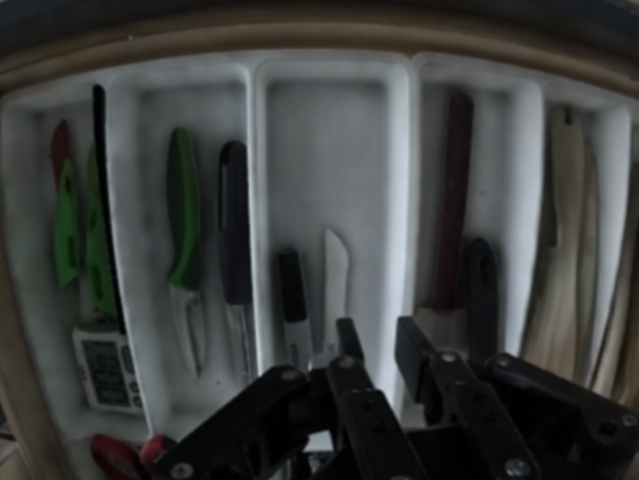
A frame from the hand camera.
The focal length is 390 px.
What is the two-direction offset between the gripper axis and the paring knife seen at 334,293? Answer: The alignment correction needed for the paring knife seen at 334,293 in the gripper's own frame is 0.6 cm to the left and 1.9 cm down.
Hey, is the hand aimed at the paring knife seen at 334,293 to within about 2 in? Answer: Yes
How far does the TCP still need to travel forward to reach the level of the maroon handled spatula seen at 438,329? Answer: That'd be 11.0 cm.
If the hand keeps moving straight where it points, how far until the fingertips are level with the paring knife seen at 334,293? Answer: Approximately 11.6 cm.
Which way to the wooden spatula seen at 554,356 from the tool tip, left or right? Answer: Right, I think.
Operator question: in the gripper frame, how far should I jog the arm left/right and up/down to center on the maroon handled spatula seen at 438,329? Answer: To center the maroon handled spatula seen at 438,329 on the tool axis, the gripper moves 7.5 cm to the right and 4.8 cm down.
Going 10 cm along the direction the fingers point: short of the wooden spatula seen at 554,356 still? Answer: No
